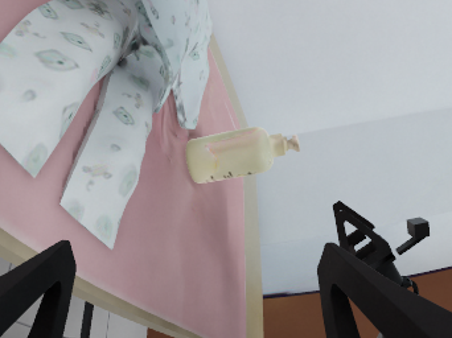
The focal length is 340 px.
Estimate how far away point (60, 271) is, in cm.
10.0
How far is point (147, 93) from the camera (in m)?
0.33
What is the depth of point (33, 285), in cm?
8.2
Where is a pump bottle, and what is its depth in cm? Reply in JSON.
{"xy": [246, 155], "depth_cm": 48.8}
